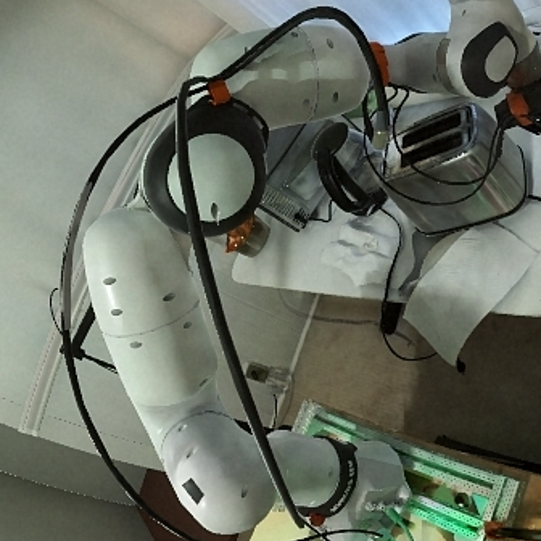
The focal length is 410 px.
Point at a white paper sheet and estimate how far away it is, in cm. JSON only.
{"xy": [491, 251], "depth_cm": 70.9}
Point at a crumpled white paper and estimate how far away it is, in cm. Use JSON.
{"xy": [353, 232], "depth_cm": 100.6}
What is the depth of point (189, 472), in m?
0.368
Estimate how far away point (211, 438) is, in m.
0.403
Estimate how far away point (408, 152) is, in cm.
74.4
